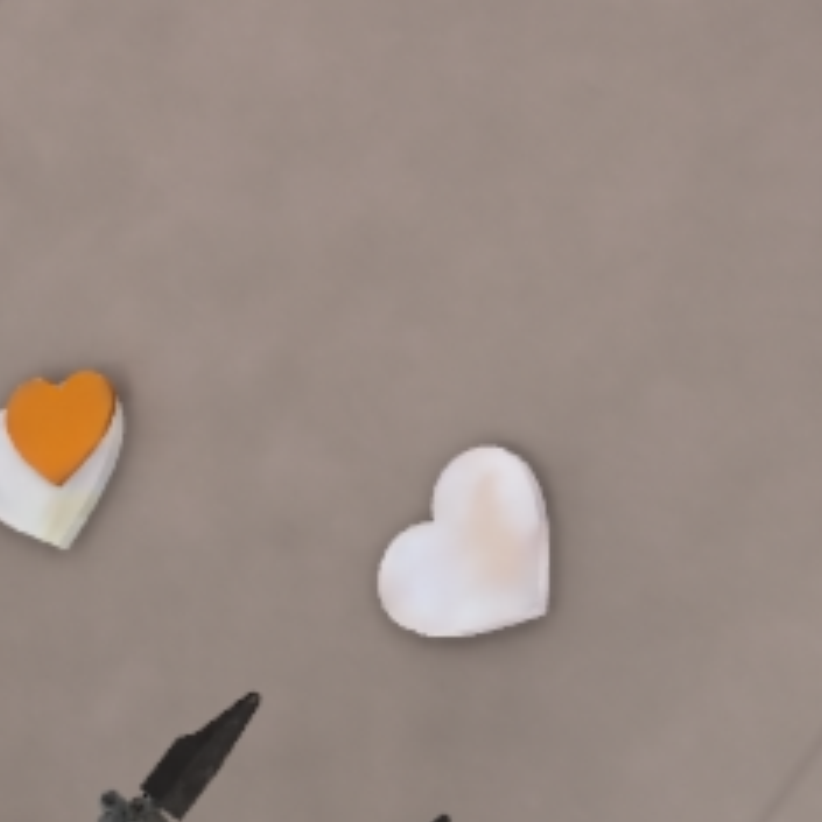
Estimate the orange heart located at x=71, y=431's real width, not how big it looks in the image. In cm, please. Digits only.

6

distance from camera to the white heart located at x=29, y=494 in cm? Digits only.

203

